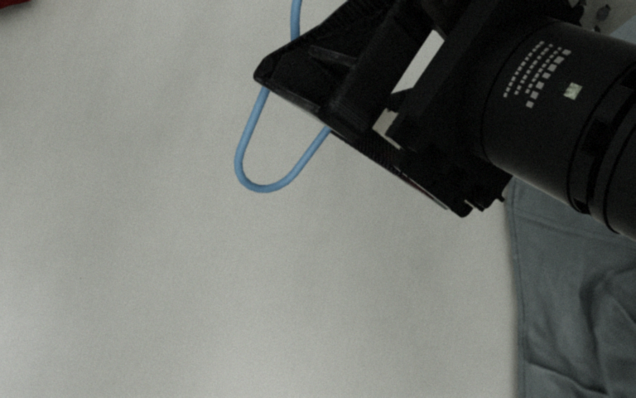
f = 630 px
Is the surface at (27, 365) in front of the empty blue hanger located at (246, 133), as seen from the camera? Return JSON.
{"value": false}
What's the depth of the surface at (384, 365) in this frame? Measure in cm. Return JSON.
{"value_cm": 47.6}
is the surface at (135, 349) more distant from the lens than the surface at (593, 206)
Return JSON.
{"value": true}
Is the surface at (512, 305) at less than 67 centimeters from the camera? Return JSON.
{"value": true}
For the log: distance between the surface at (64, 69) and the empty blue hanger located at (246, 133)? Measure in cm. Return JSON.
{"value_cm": 32.4}
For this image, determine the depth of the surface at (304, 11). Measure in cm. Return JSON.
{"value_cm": 57.2}
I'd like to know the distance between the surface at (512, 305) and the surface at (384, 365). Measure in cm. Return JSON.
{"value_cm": 11.0}
